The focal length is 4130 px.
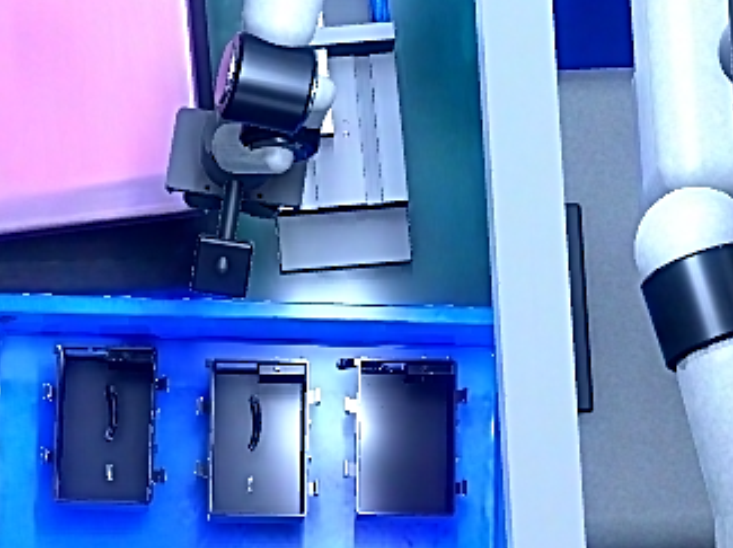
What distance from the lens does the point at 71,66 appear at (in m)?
3.209

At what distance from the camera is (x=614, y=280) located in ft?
12.775

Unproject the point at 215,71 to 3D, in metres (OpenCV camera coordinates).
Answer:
(-0.122, -0.164, 3.328)

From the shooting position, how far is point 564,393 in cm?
230.2

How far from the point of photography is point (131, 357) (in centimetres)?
323.5

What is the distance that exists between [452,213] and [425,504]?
237mm

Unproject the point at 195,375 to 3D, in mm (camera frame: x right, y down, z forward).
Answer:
(-136, 81, 3277)

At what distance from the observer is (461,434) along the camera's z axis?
3.279 m

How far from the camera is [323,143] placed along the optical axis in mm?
3278

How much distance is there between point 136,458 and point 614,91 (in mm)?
848

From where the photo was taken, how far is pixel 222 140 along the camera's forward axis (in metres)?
2.990

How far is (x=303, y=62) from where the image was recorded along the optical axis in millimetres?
2890

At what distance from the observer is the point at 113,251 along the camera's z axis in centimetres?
323.6

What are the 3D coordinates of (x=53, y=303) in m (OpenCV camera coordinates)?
(-0.244, 0.023, 3.211)
